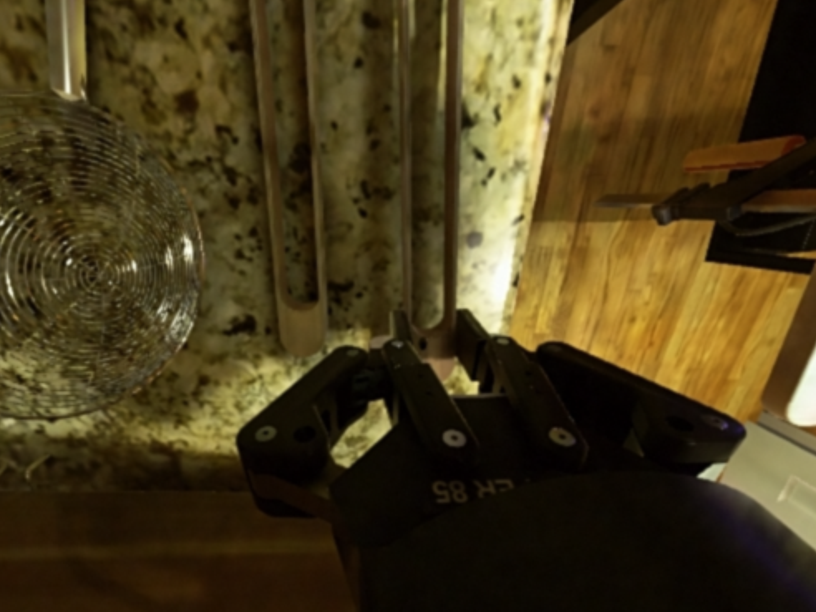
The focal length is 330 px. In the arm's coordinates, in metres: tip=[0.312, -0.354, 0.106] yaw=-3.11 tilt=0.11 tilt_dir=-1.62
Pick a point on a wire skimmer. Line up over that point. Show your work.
Wire skimmer: pixel (68, 53)
Going straight down, the gripper lands at: (420, 313)
Offset right in the picture ≈ -0.147 m
Offset up in the picture ≈ 0.115 m
Picture right, in the arm's axes = (cos(yaw), sin(yaw)) = (cos(-3.11), sin(-3.11)) = (-1.000, -0.032)
Picture up, in the arm's axes = (-sin(yaw), cos(yaw)) = (0.032, -1.000)
Move = offset right × picture right + offset up × picture up = -0.147 × (-1.000, -0.032) + 0.115 × (0.032, -1.000) = (0.151, -0.110) m
Target = tip + move = (0.312, -0.354) + (0.151, -0.110) = (0.463, -0.464) m
Length of the move = √(0.151² + (-0.110)²) = 0.187 m
Lined up before moving (within 0.02 m)? 0.187 ≥ 0.02, so no
